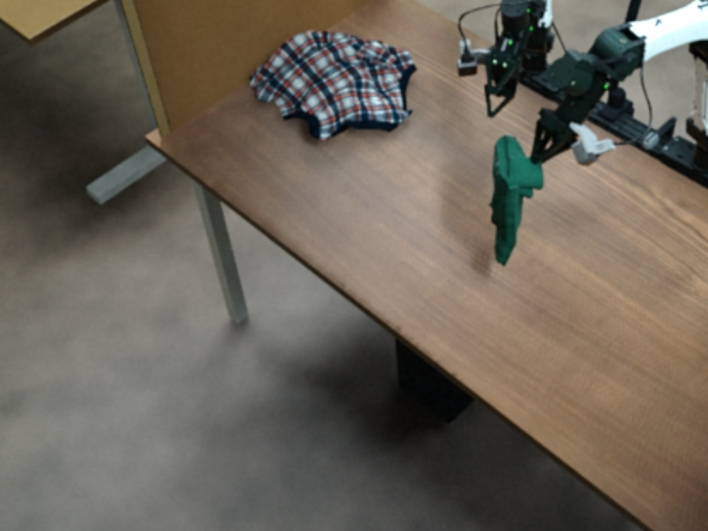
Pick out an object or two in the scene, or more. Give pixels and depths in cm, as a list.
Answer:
- green cloth (508,151): 205.2 cm

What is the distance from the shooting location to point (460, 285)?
221.6 centimetres

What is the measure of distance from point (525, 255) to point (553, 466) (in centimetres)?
75.3

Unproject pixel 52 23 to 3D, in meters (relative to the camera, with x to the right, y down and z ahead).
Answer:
(-0.820, -0.659, 2.904)

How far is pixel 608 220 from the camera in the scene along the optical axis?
2.30m

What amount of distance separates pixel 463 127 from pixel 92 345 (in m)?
1.31

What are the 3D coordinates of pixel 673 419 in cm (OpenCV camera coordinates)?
(59.5, 28.6, 197.6)

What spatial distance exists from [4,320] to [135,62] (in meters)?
0.89

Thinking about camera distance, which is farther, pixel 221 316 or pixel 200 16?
pixel 221 316

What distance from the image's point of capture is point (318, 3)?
2717mm

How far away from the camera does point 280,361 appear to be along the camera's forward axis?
9.948 feet

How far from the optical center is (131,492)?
2800 millimetres

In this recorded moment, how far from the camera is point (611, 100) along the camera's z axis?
245.3cm

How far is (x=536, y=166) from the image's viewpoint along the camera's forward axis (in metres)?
2.02

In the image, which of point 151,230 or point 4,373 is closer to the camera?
point 4,373

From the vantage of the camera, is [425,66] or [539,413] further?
[425,66]

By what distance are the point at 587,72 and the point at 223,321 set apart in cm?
156.7

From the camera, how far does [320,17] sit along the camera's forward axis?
2749 millimetres
